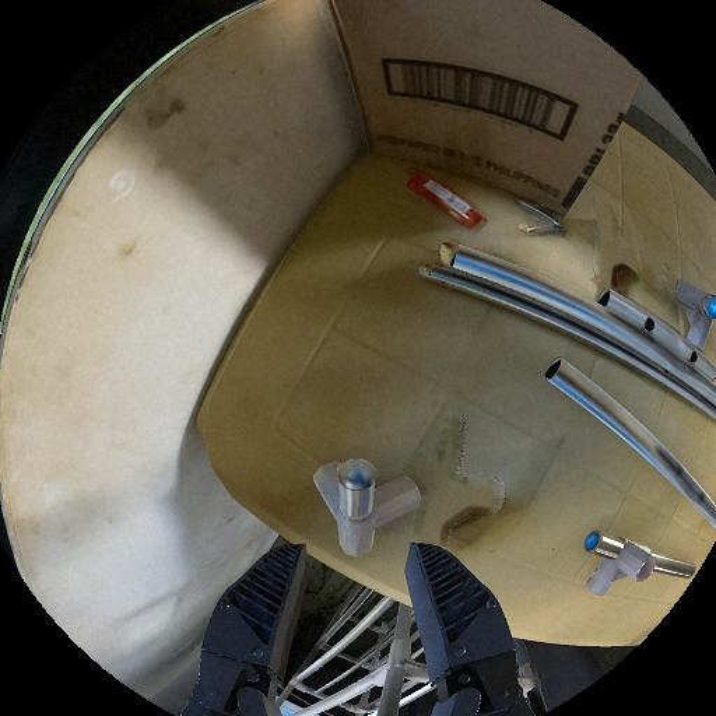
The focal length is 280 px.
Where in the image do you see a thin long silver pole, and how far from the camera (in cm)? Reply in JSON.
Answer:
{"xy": [628, 355], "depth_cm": 16.1}

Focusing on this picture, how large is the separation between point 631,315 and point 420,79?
0.859ft

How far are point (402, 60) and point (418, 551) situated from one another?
0.304 meters

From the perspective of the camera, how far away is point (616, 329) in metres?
0.160

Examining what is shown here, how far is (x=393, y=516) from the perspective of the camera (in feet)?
0.542

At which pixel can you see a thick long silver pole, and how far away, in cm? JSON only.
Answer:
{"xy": [581, 304], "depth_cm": 16.9}

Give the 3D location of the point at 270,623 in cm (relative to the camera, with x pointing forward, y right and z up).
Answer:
(6.3, -3.1, -9.5)

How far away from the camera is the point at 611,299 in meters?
0.160

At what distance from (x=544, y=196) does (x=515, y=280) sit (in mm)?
106

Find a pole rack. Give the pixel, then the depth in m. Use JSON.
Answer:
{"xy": [396, 664], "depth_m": 0.176}

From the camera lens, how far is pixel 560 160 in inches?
5.50

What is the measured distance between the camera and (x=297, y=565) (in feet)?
0.274

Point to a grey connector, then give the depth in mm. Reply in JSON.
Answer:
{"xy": [355, 513], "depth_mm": 150}

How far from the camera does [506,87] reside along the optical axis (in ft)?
0.349

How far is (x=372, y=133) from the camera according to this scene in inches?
8.61

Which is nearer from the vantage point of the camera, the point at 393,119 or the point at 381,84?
the point at 381,84

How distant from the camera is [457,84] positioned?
0.408ft

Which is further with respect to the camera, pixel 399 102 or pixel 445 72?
pixel 399 102

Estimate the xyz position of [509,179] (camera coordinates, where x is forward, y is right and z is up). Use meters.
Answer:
(0.195, 0.143, 0.168)

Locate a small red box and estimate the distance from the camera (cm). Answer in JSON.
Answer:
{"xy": [438, 195], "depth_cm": 21.9}

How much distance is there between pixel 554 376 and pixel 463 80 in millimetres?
234

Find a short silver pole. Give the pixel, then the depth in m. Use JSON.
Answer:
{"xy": [667, 339], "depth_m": 0.140}

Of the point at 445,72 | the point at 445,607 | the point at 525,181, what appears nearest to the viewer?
the point at 445,607
